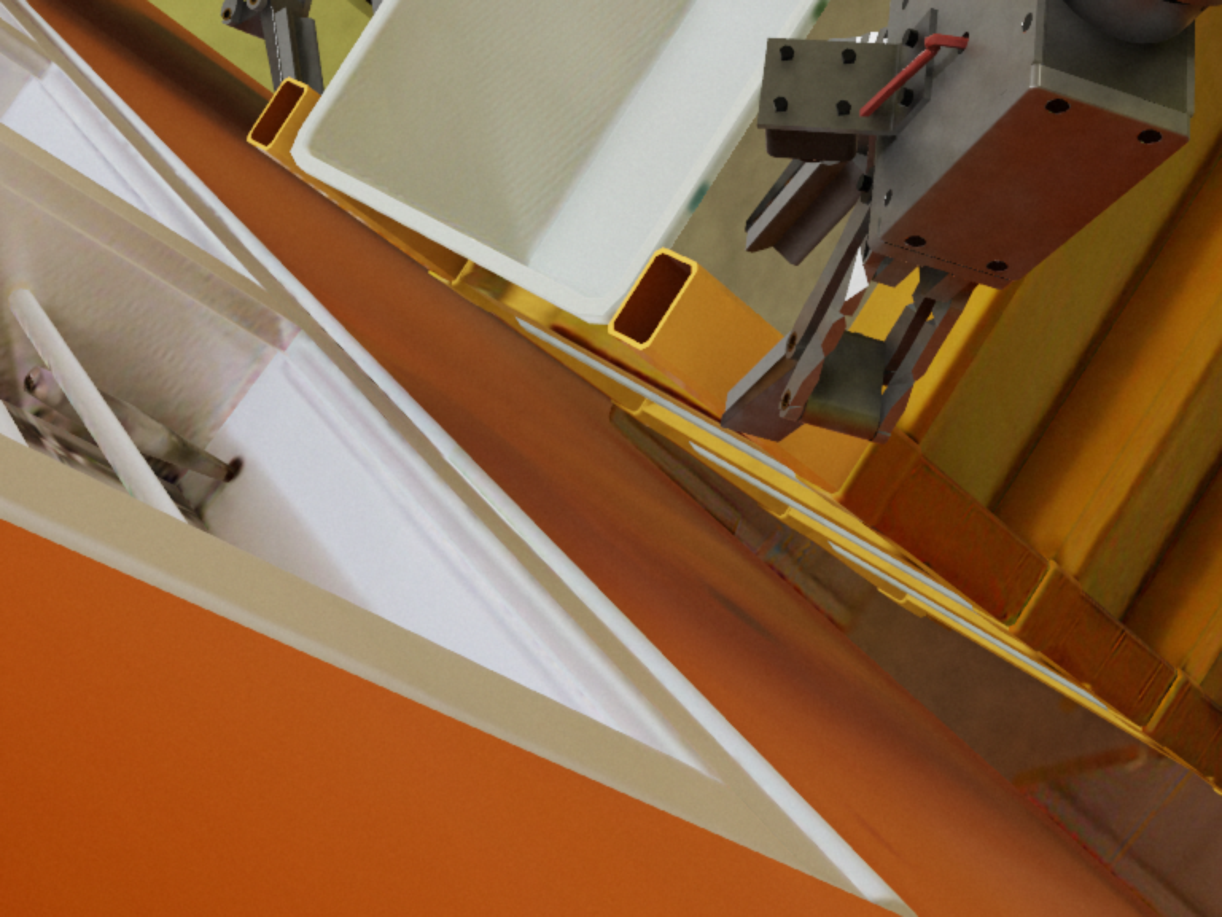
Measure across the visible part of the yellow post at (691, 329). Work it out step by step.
Real size: about 3.6 cm
Edges: (660, 372), (725, 286)
Size in the image = sqrt((725 - 660)^2 + (372 - 286)^2) = 108 px
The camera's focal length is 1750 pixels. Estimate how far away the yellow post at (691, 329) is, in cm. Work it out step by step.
Distance = focal length * real size / size in the image = 1750 * 3.6 / 108 = 58.3 cm
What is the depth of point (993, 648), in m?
1.097
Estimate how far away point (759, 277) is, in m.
0.638
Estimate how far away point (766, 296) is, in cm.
64.6
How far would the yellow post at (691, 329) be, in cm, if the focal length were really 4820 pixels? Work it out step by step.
Distance = focal length * real size / size in the image = 4820 * 3.6 / 108 = 160.7 cm
